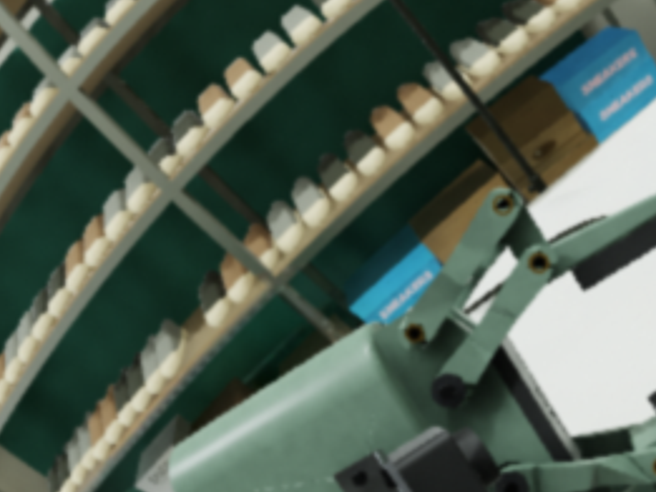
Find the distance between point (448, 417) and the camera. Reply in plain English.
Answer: The range from the camera to point (448, 417) is 168 mm.
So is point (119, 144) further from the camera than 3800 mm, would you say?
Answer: Nope
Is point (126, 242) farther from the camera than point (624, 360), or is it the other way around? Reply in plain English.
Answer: Out of point (126, 242) and point (624, 360), the one further from the camera is point (126, 242).
